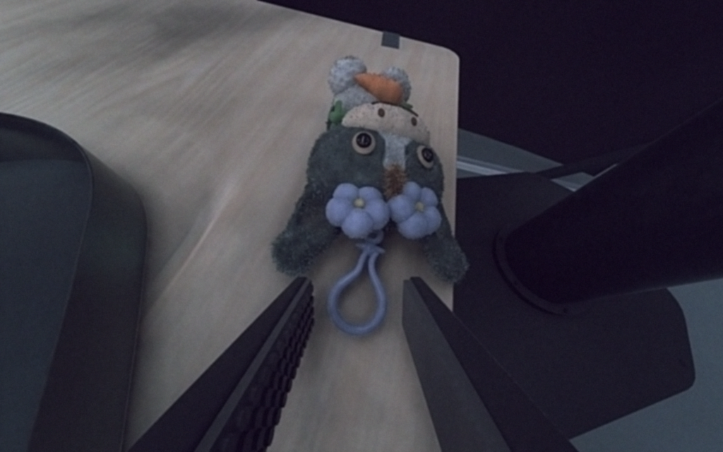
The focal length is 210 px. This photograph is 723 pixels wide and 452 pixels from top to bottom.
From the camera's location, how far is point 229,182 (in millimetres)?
131

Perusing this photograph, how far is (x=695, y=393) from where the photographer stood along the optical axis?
0.70m

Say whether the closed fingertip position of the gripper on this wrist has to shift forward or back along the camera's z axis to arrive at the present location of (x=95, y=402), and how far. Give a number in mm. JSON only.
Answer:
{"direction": "back", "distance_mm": 20}

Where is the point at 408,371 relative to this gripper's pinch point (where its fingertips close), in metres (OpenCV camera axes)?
(0.022, 0.033, 0.006)

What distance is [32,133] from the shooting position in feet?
0.35

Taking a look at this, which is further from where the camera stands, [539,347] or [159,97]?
[539,347]

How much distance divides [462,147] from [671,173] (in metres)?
1.11

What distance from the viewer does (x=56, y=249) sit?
0.327 ft

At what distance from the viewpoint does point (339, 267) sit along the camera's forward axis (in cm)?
11.2

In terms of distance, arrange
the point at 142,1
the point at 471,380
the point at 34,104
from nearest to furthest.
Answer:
1. the point at 471,380
2. the point at 34,104
3. the point at 142,1

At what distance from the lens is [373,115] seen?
96 millimetres

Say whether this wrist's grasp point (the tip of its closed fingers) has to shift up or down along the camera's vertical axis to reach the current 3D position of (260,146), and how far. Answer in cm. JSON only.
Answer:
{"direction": "up", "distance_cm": 8.8}

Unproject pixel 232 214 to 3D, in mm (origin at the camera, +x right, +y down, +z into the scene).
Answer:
(-74, -7, 120)

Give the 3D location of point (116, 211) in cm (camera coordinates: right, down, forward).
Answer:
(-10.9, -0.6, 9.3)

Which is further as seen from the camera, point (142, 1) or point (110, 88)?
point (142, 1)

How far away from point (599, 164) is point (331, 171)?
4.566 ft

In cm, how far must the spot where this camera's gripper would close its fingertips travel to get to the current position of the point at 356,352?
2.6

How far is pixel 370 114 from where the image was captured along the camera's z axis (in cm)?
9.6

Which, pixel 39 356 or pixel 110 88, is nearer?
pixel 39 356

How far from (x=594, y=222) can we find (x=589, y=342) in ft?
0.78

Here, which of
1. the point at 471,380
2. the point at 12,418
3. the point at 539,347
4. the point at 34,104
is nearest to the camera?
the point at 471,380

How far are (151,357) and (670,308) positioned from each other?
2.481ft

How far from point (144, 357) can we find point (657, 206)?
0.42 meters

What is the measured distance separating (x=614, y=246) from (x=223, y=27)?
0.51 meters

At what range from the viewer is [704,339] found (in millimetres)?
800

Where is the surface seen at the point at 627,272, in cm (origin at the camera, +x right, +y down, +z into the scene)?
(32.4, 5.7, 25.5)

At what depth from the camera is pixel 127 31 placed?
20.2 centimetres
